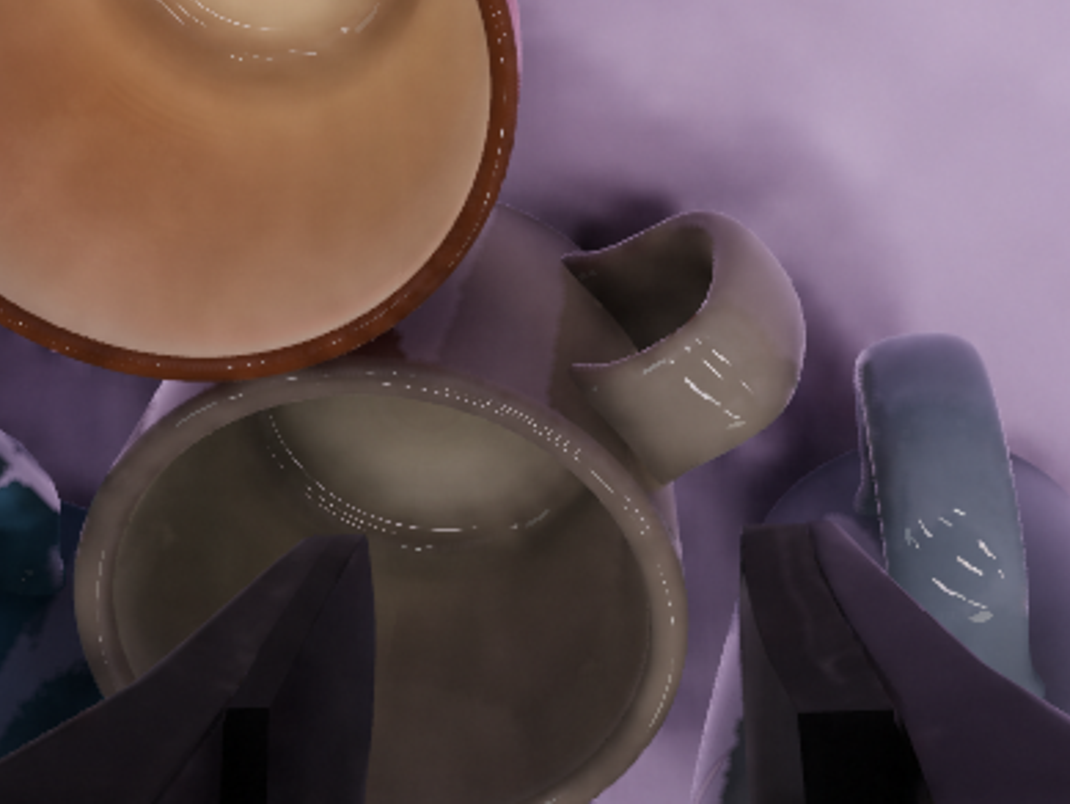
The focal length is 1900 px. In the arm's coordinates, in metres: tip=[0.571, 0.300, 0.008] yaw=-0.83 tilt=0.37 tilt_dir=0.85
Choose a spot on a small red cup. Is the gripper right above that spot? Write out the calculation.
Small red cup: at (281, 31)
Going straight down, the gripper lands at: (593, 26)
Offset right in the picture ≈ -0.037 m
Offset up in the picture ≈ 0.001 m
Picture right, in the arm's axes = (cos(yaw), sin(yaw)) = (cos(-0.83), sin(-0.83)) = (0.675, -0.738)
Picture up, in the arm's axes = (-sin(yaw), cos(yaw)) = (0.738, 0.675)
Move = offset right × picture right + offset up × picture up = -0.037 × (0.675, -0.738) + 0.001 × (0.738, 0.675) = (-0.024, 0.028) m
Target = tip + move = (0.571, 0.300) + (-0.024, 0.028) = (0.547, 0.328) m
Distance to move = √((-0.024)² + 0.028²) = 0.037 m
Lined up (within 0.02 m)? 0.037 ≥ 0.02, so no
